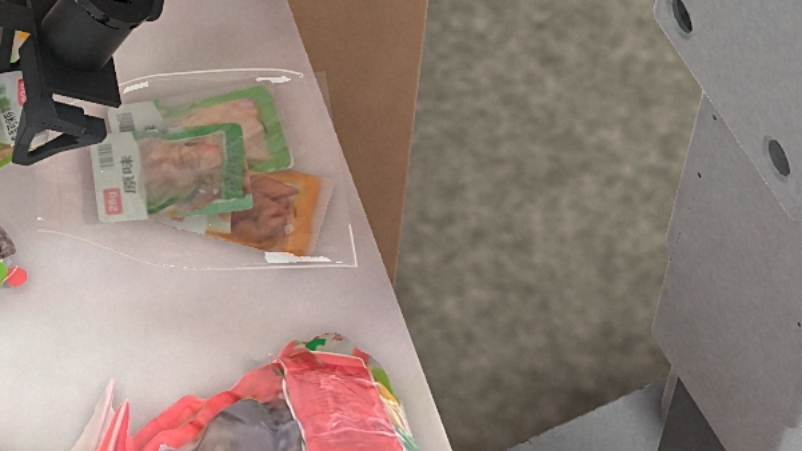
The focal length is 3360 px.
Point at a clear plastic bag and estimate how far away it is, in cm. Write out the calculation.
Pixel: (155, 179)
Edge pixels: (28, 175), (341, 166)
Apparent size = sqrt((341 - 28)^2 + (175 - 166)^2) = 313 px
Real size ≈ 25.5 cm
Distance = focal length * real size / apparent size = 3360 * 25.5 / 313 = 273.7 cm
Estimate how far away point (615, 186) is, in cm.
357.5
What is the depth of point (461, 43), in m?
3.66
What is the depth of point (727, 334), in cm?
246.3
